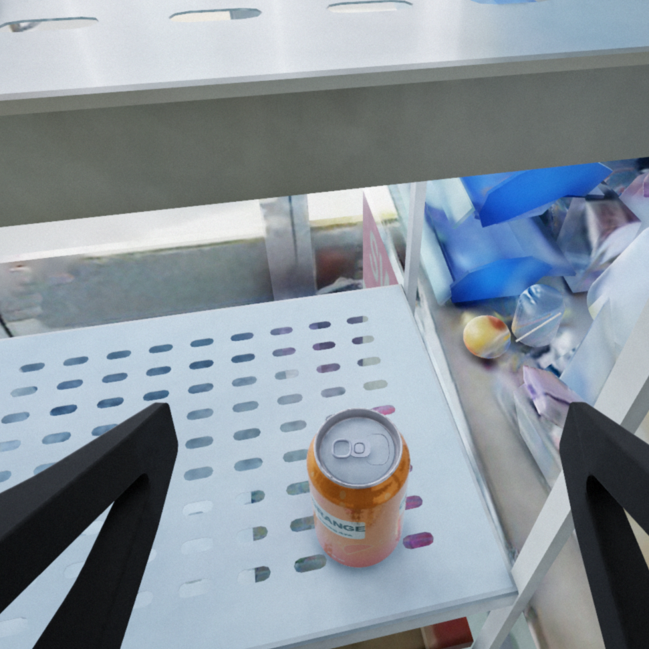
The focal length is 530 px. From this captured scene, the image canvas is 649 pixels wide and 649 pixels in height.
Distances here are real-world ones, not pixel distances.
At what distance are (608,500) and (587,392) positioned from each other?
34.2 centimetres

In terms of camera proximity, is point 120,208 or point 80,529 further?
point 120,208

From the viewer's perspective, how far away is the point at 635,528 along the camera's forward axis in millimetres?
357

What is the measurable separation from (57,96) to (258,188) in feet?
0.131

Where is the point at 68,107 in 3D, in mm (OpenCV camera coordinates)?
(-46, -40, 98)

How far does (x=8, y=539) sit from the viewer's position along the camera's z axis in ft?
0.236

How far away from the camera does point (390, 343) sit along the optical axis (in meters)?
0.528

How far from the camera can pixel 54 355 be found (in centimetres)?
54.1

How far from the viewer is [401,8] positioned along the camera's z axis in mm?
649

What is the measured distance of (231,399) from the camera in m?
0.492

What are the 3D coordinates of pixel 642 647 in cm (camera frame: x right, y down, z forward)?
(5.2, 5.2, 8.6)

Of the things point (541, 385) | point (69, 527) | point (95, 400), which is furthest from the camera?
point (95, 400)

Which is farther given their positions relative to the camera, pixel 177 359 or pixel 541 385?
pixel 177 359

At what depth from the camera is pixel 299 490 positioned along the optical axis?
0.596m

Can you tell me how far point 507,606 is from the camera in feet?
1.256

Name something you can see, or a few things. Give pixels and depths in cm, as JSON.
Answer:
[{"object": "orange can", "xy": [364, 451], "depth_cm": 32.3}, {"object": "white rack", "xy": [279, 127], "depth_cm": 10.5}]

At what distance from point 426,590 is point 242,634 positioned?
0.407 ft

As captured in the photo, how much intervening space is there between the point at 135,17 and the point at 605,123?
0.384ft
